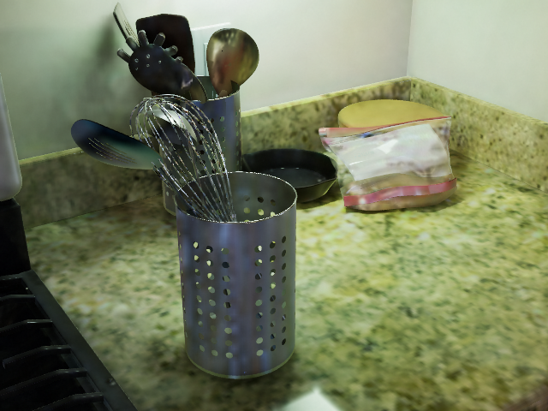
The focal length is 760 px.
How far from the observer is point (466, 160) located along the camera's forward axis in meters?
1.31

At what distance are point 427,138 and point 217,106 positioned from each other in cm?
33.8

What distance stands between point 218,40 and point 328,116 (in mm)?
287

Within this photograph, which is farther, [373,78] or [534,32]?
[373,78]

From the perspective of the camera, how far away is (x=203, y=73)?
116.0 centimetres

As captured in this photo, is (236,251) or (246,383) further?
(246,383)

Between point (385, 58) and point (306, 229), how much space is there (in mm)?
444

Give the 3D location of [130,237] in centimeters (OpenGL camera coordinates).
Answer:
(-19.9, -4.5, -105.3)

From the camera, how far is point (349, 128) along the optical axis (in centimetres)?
118.6

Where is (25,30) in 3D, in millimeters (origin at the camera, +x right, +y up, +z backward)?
(-326, 230, -996)

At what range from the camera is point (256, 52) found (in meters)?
1.10

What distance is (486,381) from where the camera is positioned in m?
0.78

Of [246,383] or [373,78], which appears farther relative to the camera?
[373,78]

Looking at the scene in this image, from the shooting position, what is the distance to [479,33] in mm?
1245

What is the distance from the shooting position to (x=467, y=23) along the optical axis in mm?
1260

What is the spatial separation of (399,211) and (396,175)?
53 mm

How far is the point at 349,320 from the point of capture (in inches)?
34.47
